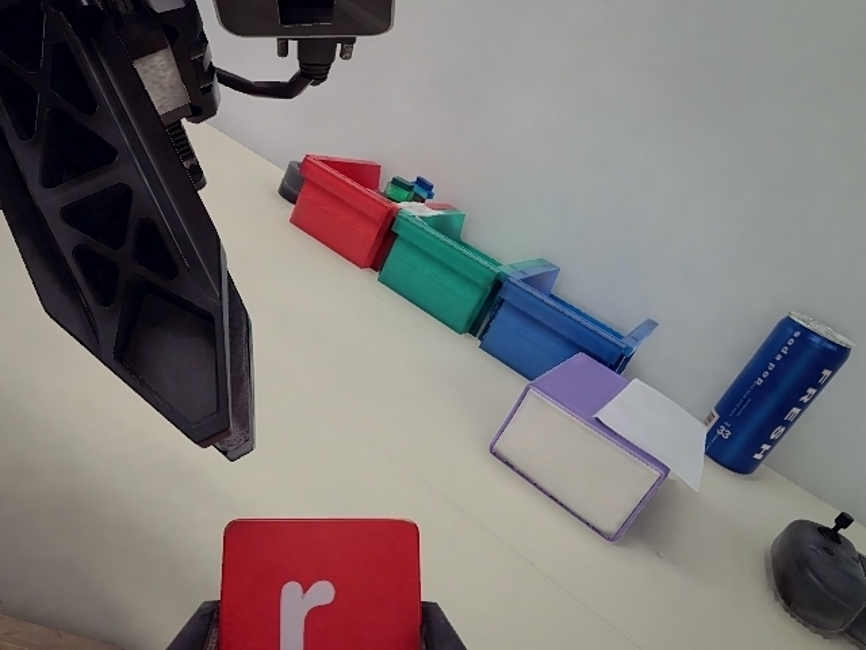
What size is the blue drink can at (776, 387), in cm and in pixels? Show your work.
Physical size ≈ 14.9 cm
Opposite edges: (718, 465), (824, 325)
Apparent size = sqrt((824 - 718)^2 + (465 - 325)^2) = 176 px
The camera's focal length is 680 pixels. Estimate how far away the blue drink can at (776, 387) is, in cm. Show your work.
Depth = focal length * physical size / apparent size = 680 * 14.9 / 176 = 57.6 cm
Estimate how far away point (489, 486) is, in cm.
42.7
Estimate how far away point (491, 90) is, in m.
0.753
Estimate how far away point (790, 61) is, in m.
0.608
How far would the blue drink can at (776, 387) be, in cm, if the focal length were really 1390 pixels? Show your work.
Depth = focal length * physical size / apparent size = 1390 * 14.9 / 176 = 117.7 cm
